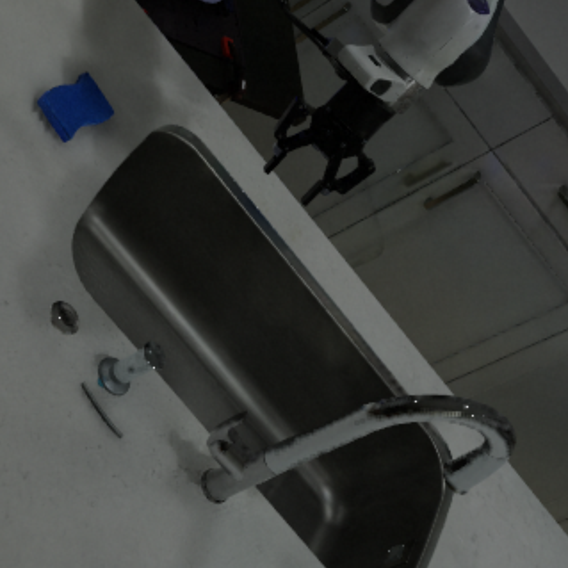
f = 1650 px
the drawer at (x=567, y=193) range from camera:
3.65 meters
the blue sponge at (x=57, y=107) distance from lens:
2.22 meters
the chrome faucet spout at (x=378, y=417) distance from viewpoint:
2.01 meters
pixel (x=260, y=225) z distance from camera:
2.53 meters
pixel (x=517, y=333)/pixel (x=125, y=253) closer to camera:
pixel (x=125, y=253)
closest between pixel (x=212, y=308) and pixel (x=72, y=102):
pixel (x=72, y=102)
